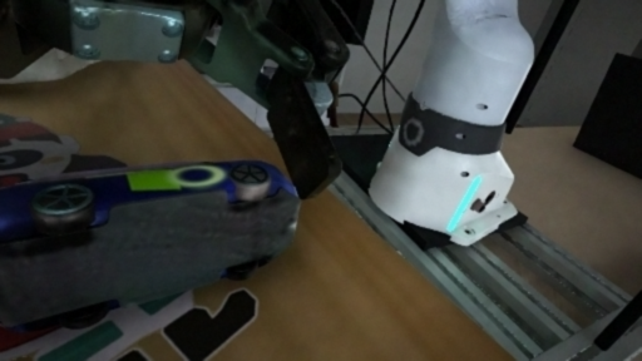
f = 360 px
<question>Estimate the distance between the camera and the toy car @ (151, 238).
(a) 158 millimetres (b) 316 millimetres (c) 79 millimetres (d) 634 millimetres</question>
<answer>(c)</answer>
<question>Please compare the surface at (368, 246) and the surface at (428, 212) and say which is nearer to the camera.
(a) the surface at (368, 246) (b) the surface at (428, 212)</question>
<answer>(a)</answer>
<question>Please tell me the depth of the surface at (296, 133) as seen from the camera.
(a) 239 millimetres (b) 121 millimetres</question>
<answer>(b)</answer>
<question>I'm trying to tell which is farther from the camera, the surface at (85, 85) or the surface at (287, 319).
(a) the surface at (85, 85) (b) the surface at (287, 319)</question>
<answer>(a)</answer>
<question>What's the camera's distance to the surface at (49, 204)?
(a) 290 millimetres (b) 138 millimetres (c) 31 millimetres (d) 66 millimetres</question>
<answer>(d)</answer>
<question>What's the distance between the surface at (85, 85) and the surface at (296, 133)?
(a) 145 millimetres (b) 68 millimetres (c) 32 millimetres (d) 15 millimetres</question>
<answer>(a)</answer>
